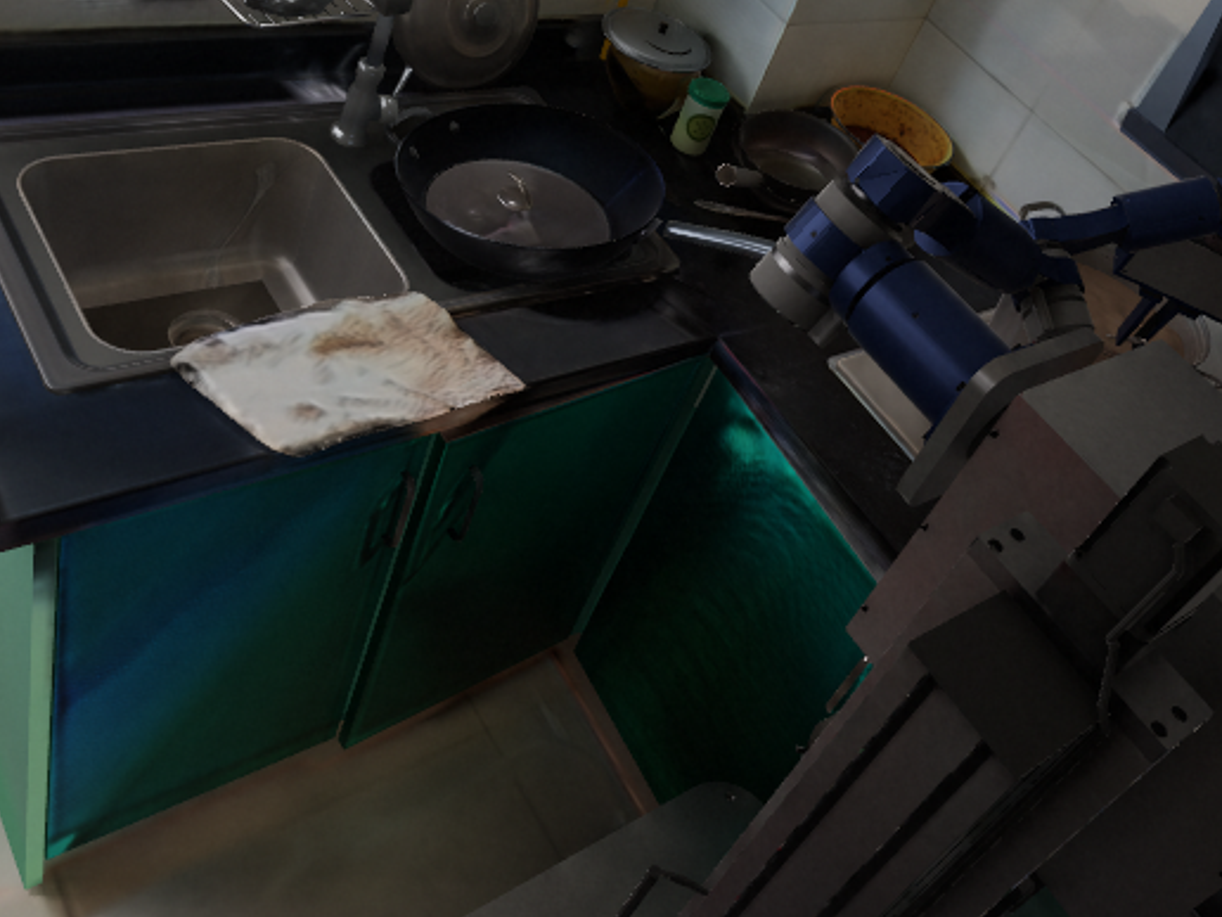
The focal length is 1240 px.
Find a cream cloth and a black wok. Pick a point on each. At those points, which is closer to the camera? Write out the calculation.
Cream cloth: at (278, 382), depth ≈ 125.4 cm
Black wok: at (562, 136), depth ≈ 170.6 cm
Compare the depths: 125.4 < 170.6
Answer: cream cloth
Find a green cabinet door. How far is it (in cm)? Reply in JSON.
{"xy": [524, 486], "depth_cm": 152.6}
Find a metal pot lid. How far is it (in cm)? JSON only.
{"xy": [470, 8], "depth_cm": 167.1}
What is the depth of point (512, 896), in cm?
137.5
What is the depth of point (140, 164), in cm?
145.7
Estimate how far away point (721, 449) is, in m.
1.601
